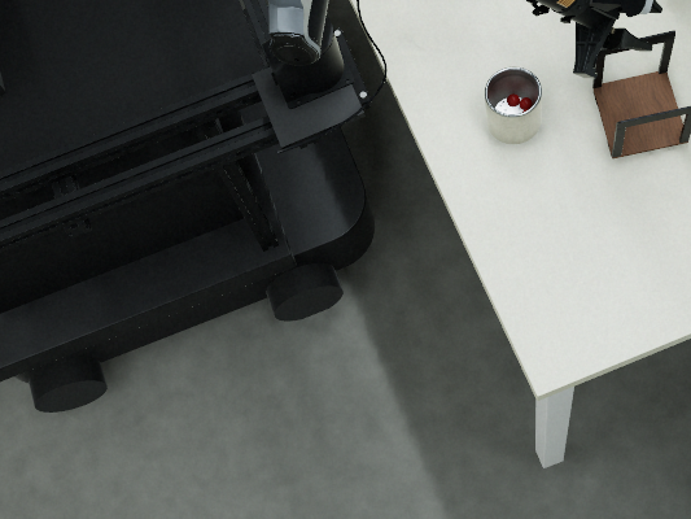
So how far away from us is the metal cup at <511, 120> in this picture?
Approximately 1.40 m.
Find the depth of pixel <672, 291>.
Estimated at 1.37 m.
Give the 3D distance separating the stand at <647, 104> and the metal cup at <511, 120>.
Estimated: 0.19 m.
